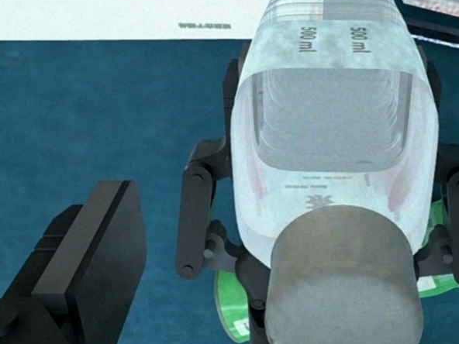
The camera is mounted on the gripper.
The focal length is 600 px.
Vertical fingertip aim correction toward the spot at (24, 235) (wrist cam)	Down
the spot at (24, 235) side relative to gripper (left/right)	Left
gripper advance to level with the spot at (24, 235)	29.1 cm
